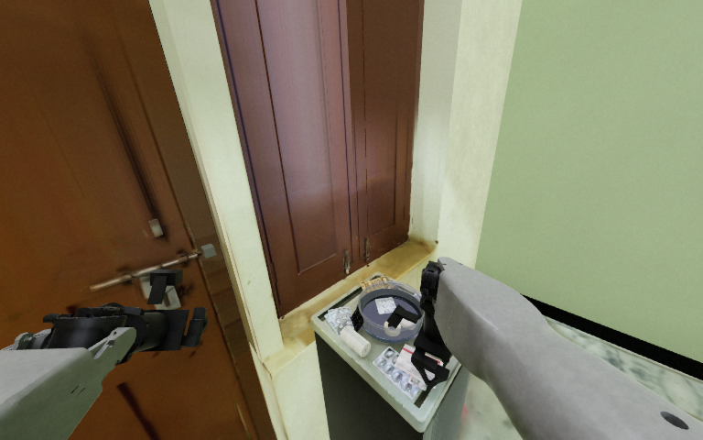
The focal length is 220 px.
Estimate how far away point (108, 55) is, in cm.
42.1
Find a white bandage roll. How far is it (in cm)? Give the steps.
Position in the image: (361, 342)
Opposite edges: (341, 330), (368, 352)
Apparent span = √((368 - 341)² + (352 - 330)²) = 35 px
Real span ≈ 8.5 cm
Distance = focal length × real span / apparent span = 220 × 8.5 / 35 = 53.4 cm
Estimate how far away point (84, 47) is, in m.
0.400
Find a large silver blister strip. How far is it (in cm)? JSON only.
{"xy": [381, 364], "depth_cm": 52.1}
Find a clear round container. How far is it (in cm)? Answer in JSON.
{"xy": [369, 324], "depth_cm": 58.7}
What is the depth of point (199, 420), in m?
0.713
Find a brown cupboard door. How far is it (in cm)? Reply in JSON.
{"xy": [307, 173], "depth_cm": 76.6}
